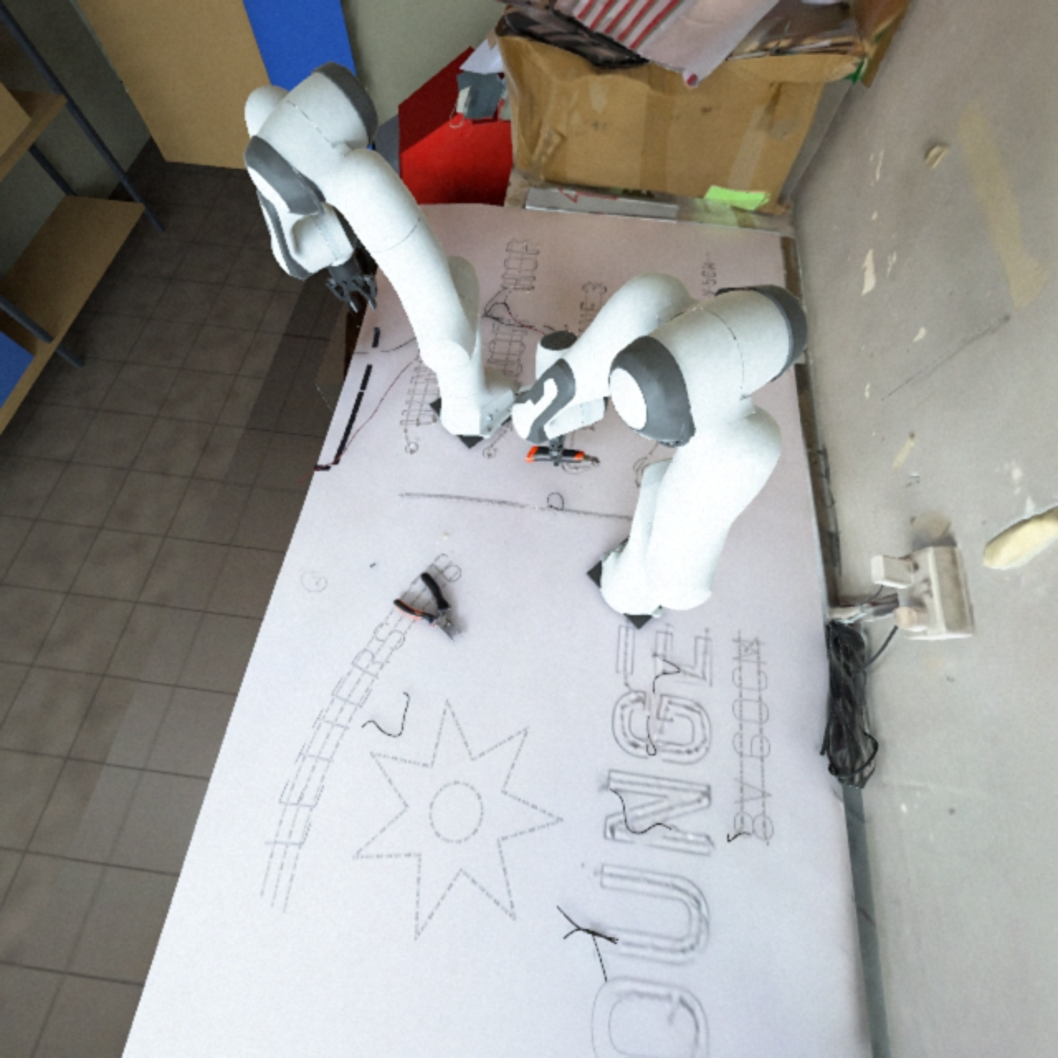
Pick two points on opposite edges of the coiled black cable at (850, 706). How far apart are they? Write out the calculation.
Real span: about 30.9 cm
Opposite edges: (848, 784), (854, 628)
Span in the image = sqrt((854 - 848)^2 + (784 - 628)^2) = 156 px
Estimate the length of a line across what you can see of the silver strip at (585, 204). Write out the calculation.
Real span: about 49.8 cm
Opposite edges: (527, 198), (677, 216)
Span in the image = sqrt((677 - 527)^2 + (216 - 198)^2) = 151 px
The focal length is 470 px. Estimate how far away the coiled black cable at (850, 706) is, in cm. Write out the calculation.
Distance from the camera = focal length * real span / span in the image = 470 * 30.9 / 156 = 93.1 cm
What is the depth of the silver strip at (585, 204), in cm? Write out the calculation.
Distance from the camera = focal length * real span / span in the image = 470 * 49.8 / 151 = 155.0 cm
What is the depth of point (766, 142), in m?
1.354
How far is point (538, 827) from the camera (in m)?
0.913
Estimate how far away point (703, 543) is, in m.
0.657
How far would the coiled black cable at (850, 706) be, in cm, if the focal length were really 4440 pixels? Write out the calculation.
Distance from the camera = focal length * real span / span in the image = 4440 * 30.9 / 156 = 879.5 cm
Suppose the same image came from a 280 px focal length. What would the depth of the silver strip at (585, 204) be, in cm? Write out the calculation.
Distance from the camera = focal length * real span / span in the image = 280 * 49.8 / 151 = 92.3 cm
